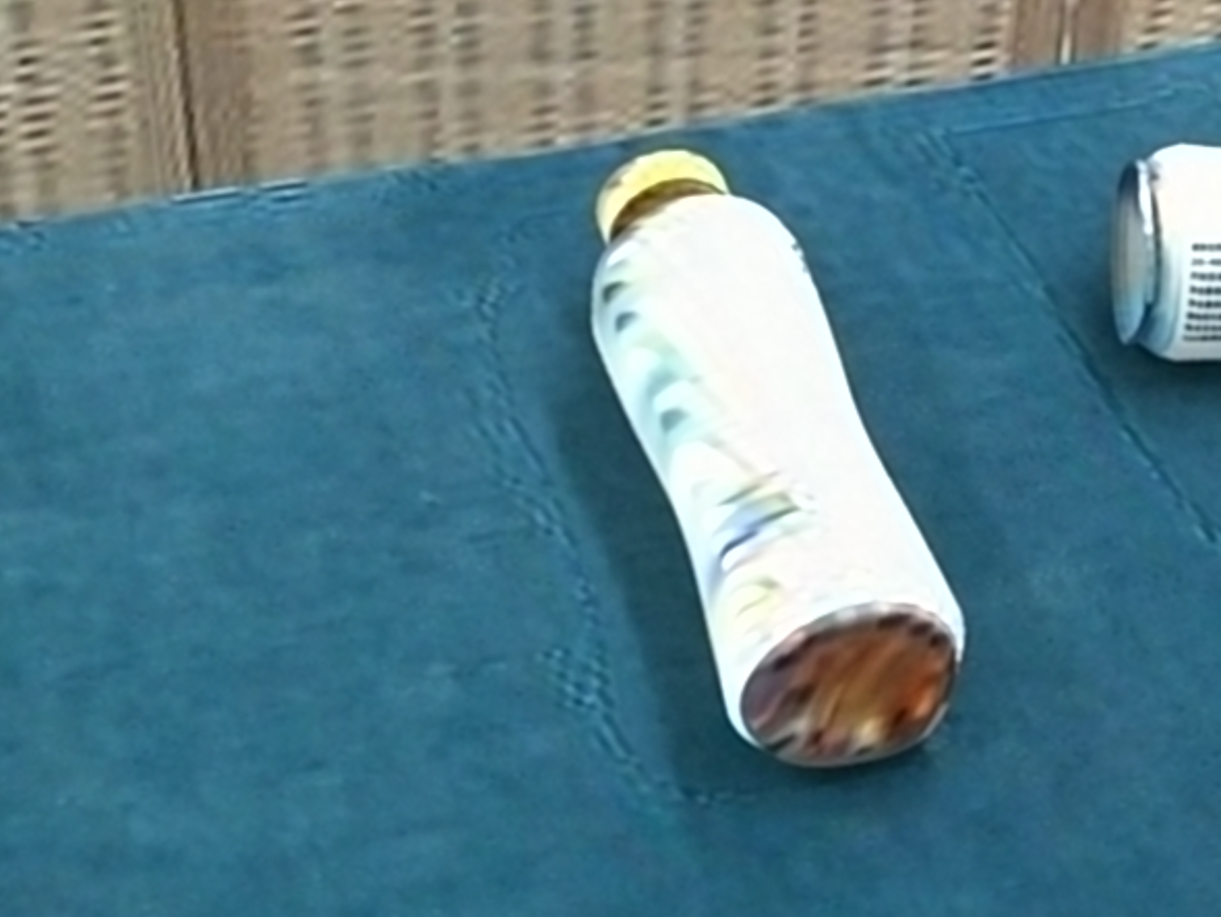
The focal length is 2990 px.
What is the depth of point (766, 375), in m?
0.840
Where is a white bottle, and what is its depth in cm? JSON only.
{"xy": [739, 431], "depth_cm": 82.5}
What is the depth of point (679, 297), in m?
0.865
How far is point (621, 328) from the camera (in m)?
0.876
